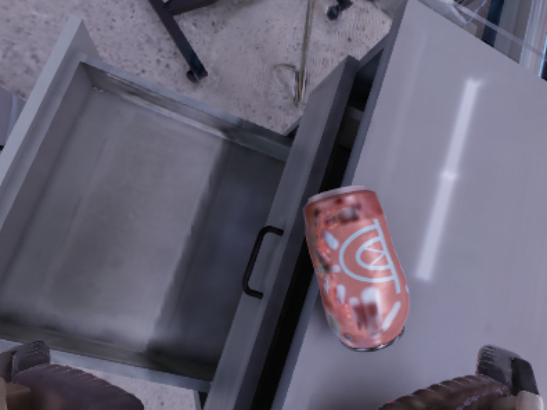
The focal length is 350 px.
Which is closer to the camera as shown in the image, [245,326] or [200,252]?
[245,326]

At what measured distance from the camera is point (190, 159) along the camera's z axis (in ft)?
2.518

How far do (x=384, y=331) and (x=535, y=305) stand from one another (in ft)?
0.817

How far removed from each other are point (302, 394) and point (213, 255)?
49.8 cm

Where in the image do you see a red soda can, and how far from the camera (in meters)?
[352, 283], 0.249 meters

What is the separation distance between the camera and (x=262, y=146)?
2.545ft

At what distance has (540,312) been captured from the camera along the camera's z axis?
14.82 inches

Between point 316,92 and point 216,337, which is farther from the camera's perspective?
point 216,337

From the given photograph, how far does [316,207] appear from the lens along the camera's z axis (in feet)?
0.848

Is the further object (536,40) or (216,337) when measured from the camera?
(536,40)

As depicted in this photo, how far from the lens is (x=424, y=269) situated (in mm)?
338

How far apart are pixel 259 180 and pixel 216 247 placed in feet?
0.597

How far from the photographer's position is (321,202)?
25.5 centimetres

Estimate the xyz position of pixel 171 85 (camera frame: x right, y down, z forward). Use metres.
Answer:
(-0.333, -0.389, 1.148)

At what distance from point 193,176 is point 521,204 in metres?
0.598

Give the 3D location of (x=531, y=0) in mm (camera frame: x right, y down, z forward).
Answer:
(799, -632, 1076)

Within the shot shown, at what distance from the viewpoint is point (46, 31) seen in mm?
1061

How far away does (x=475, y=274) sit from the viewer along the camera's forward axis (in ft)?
1.166
